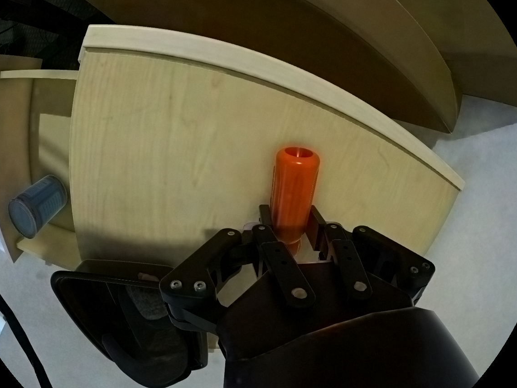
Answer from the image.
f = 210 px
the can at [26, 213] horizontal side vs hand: Left.
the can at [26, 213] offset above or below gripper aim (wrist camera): Down: 2.7 centimetres.
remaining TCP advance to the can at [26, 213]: 1.1 centimetres.
